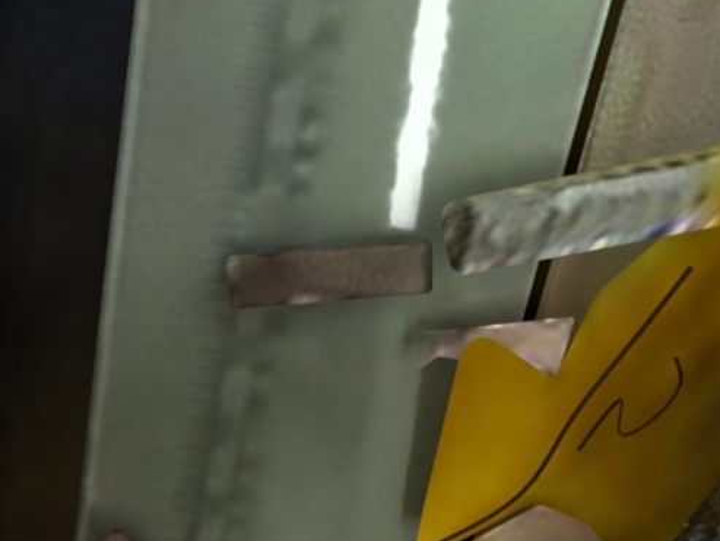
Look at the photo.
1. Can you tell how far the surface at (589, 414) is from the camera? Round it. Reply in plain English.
Looks like 0.26 m.
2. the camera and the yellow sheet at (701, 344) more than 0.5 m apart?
Nope
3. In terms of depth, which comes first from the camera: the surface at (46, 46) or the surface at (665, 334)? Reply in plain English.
Should be the surface at (665, 334).
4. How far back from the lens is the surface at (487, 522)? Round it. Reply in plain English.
0.27 m.
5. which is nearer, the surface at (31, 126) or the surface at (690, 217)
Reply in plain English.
Should be the surface at (690, 217).
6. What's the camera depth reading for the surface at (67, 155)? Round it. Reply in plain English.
The camera is 0.69 m from the surface at (67, 155).
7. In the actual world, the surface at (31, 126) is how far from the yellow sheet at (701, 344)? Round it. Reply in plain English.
Roughly 0.55 m in a straight line.
